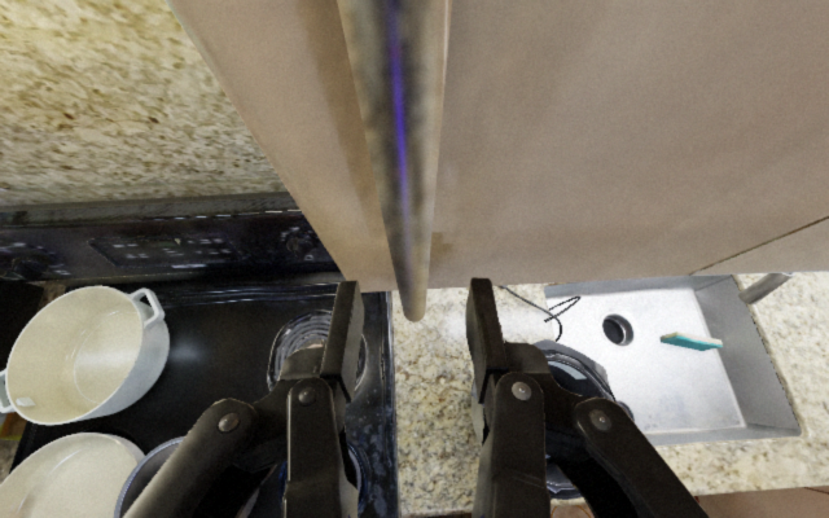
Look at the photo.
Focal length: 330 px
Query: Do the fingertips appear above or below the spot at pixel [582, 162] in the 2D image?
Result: below
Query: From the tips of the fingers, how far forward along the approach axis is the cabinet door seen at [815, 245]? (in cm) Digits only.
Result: 6.5
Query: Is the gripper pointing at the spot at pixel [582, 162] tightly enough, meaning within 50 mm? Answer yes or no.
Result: no
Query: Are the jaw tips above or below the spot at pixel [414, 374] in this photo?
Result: above
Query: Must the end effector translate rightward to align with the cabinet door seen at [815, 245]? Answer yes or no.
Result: yes
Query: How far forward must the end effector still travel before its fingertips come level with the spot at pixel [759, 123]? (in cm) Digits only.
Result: 1.4
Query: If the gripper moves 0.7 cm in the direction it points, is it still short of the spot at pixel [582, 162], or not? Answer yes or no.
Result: yes
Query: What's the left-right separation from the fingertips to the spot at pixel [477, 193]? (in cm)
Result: 2.3 right
